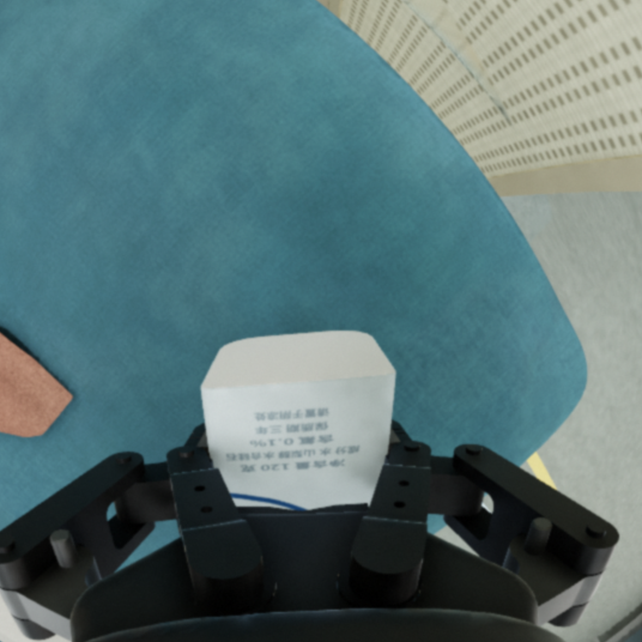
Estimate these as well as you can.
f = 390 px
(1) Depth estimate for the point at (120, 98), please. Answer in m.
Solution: About 0.188 metres
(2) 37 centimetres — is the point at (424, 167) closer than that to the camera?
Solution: Yes
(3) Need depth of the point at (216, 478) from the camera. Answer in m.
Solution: About 0.083 metres
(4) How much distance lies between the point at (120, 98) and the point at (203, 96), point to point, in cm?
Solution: About 5.2 centimetres
